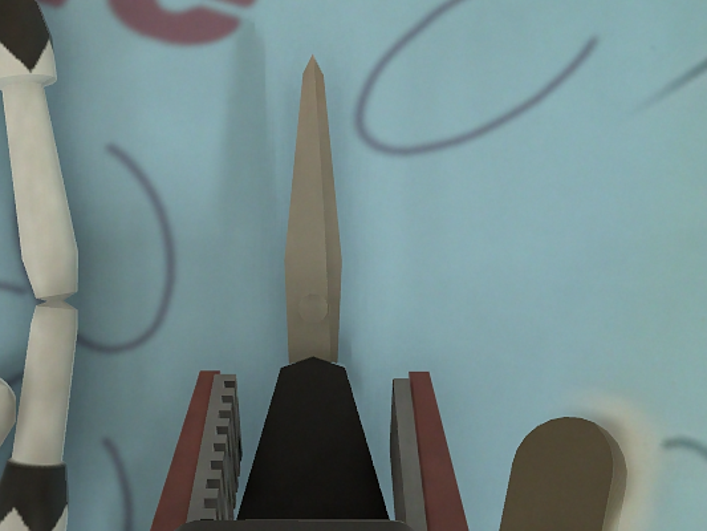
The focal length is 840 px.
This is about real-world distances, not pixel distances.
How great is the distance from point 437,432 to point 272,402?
0.03 metres

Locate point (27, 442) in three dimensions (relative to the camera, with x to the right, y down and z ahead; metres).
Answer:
(-0.066, 0.036, 0.168)

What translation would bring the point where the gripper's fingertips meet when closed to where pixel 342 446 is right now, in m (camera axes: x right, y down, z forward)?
(0.005, 0.006, -0.004)

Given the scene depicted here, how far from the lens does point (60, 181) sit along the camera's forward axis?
17.4 centimetres

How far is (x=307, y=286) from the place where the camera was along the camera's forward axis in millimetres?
160

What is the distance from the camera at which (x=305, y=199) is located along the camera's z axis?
0.16 meters

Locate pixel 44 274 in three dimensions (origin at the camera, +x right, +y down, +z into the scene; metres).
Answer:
(-0.063, 0.002, 0.170)

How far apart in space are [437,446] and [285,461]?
1.25 inches

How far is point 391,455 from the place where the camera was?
0.16m

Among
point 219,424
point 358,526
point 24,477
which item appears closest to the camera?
point 358,526

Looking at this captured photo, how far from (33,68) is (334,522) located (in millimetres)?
127

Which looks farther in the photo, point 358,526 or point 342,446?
point 342,446

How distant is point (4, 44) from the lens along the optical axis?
0.17 metres

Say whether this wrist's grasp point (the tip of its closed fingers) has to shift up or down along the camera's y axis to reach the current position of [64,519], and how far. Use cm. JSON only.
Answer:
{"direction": "down", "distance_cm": 2.4}

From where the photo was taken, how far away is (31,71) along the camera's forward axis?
168 millimetres

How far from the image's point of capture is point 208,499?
0.13 meters

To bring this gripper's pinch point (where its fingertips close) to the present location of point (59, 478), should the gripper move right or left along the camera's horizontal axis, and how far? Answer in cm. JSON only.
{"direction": "left", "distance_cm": 5.3}

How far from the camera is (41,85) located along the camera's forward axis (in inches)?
6.84

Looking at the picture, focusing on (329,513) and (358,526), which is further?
(329,513)

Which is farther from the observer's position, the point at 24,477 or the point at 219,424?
the point at 24,477

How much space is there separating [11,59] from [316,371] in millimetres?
87

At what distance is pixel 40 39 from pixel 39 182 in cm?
2.9

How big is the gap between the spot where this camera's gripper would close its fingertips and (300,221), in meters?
0.04

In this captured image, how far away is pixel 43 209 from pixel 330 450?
2.99 inches

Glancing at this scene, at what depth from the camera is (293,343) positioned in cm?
16.0

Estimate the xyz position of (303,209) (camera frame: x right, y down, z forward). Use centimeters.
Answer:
(-1.0, -1.1, 16.1)

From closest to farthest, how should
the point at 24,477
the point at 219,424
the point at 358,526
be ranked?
the point at 358,526 → the point at 219,424 → the point at 24,477
